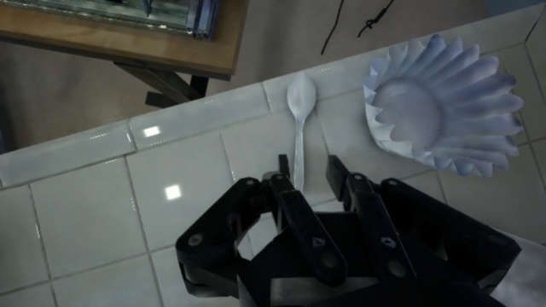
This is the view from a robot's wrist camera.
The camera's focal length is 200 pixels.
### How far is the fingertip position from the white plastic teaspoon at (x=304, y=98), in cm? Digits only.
8.1

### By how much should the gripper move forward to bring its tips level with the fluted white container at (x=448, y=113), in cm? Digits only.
6.1

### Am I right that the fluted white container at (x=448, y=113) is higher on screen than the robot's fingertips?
Yep.

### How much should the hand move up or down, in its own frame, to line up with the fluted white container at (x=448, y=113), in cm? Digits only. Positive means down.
-3.1

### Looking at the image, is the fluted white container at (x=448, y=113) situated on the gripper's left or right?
right

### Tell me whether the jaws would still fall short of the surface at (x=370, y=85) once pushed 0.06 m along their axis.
Nope.

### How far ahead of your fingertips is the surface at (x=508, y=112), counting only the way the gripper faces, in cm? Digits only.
1.2

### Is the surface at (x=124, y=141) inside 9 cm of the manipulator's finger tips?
Nope.

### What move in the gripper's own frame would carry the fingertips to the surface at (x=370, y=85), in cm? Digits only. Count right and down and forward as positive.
6.3, -6.2, 3.9

